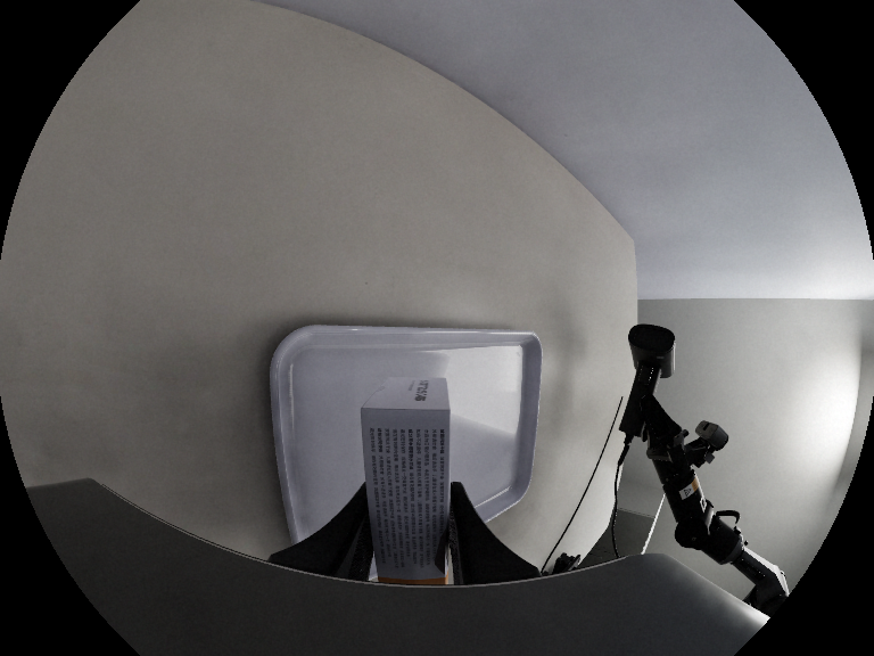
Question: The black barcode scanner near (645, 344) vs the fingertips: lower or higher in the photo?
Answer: The black barcode scanner near (645, 344) is higher in the photo.

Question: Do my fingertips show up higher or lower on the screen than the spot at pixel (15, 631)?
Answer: In the photo, the fingertips appear higher than the spot at pixel (15, 631).

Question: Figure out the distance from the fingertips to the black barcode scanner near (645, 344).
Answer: I'd put it at 0.380 m.

